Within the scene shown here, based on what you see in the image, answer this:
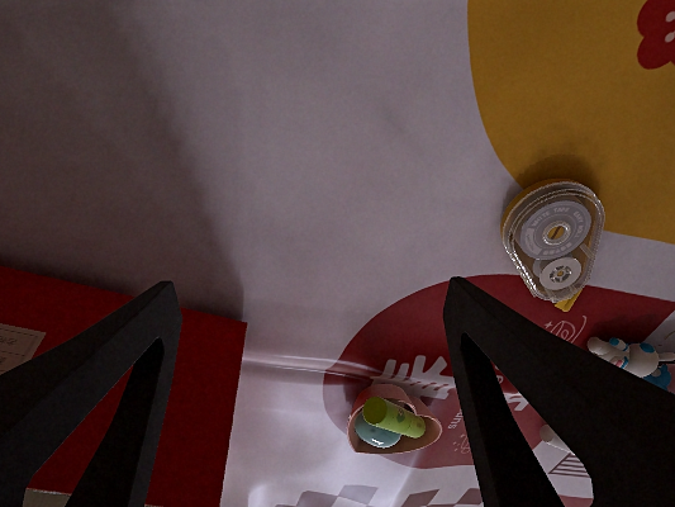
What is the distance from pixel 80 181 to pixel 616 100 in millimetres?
255

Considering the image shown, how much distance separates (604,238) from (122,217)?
0.265 meters

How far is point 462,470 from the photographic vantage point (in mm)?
397

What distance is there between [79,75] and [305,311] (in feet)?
0.534

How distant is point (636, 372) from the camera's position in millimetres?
296

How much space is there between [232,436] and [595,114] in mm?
322

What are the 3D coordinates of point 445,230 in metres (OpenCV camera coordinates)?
(0.059, -0.013, 0.240)

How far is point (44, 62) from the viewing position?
0.580 feet

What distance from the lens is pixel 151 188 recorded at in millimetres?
211

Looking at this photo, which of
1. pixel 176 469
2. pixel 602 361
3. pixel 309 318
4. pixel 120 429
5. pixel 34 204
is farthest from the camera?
pixel 309 318

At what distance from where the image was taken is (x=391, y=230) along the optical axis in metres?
0.236

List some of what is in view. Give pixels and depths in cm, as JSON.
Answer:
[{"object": "correction tape", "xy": [546, 251], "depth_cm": 23.4}, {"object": "green cylinder", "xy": [379, 408], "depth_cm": 27.4}]

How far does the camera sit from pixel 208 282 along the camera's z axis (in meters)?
0.243

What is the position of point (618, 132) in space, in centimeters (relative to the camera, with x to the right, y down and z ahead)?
(13.4, -5.8, 21.1)

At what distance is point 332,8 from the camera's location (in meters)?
0.174

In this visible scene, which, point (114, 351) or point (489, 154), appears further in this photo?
point (489, 154)

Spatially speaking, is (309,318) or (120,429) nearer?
(120,429)

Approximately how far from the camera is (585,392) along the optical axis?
6.2 cm
